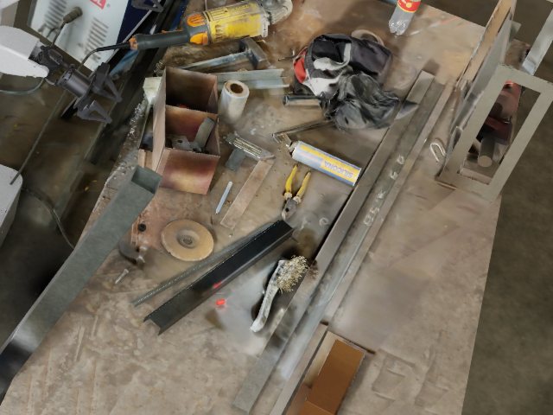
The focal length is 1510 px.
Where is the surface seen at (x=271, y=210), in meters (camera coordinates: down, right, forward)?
(0.009, -0.013, 4.239)

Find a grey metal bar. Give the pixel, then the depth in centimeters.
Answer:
[51, 312], 341.8 centimeters

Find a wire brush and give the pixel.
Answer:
(283, 274)

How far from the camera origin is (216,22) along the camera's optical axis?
14.961ft

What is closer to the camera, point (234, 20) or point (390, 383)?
point (390, 383)

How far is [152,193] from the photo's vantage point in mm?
3123

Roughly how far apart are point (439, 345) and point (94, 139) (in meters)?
1.770

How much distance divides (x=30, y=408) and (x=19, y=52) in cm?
93.4

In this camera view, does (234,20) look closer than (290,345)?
No

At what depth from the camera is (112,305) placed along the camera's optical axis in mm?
3858

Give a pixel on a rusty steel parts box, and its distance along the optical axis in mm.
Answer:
(179,123), 4224 mm

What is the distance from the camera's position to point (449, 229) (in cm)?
438.9

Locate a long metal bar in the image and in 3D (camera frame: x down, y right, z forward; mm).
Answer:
[297, 371], at (419, 54, 3864)

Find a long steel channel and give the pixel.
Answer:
(244,405)

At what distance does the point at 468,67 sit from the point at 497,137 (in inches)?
13.68

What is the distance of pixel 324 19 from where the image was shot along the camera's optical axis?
4870 mm

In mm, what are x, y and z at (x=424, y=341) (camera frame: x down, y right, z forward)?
(363, 400, 4074)

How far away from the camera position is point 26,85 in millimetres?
5594

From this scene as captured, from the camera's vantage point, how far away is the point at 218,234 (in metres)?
4.122

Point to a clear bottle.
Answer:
[400,17]

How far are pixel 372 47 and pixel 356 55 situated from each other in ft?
0.323

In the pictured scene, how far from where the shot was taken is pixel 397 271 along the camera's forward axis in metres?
4.220

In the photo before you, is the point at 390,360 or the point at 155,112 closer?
the point at 390,360
